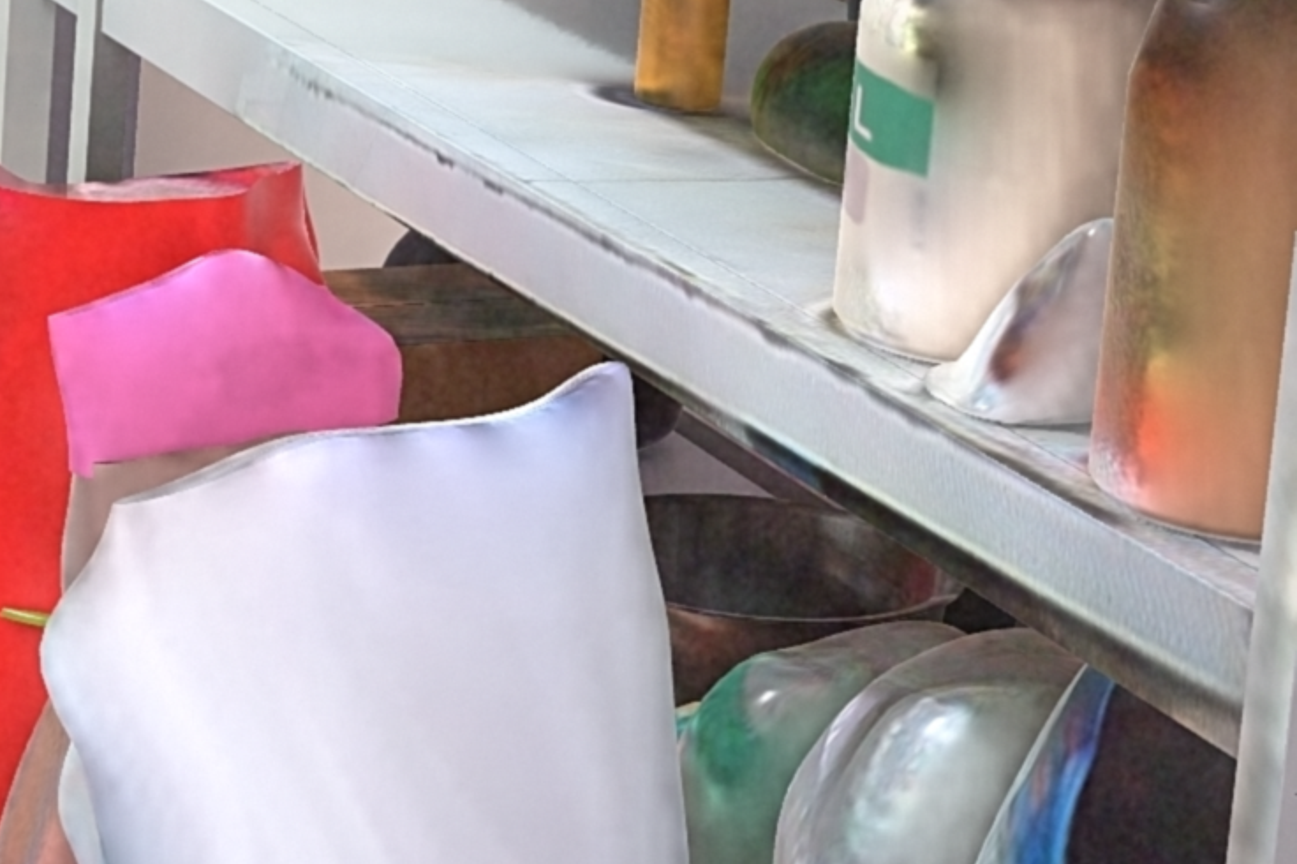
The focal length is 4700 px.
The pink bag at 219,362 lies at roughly 2.8 metres from the camera.
